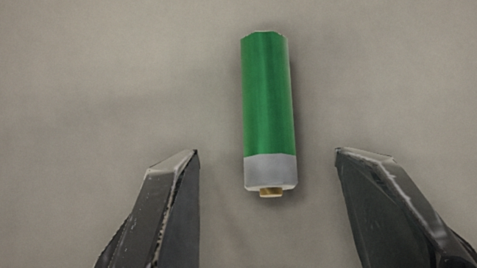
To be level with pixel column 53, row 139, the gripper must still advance 0.011 m.
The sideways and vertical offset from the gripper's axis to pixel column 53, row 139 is 0.063 m to the left and 0.002 m up.
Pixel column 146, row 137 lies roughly 0.037 m from the fingertips.
